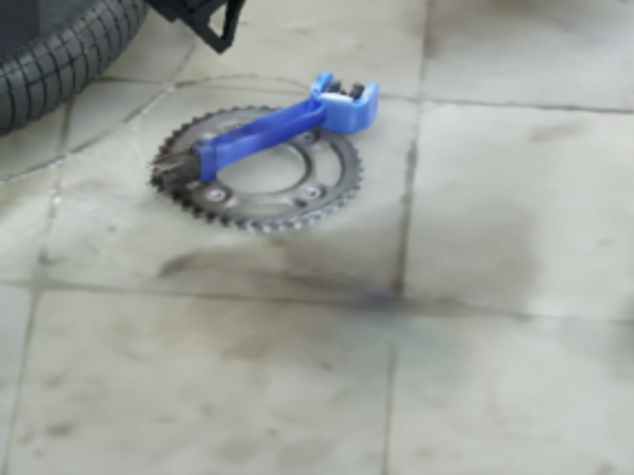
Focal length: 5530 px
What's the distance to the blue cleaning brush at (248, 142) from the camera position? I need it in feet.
Depth: 14.7 feet.
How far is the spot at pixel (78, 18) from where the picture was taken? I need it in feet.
14.9 feet, roughly.
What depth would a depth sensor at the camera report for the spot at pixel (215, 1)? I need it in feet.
That's 14.1 feet.
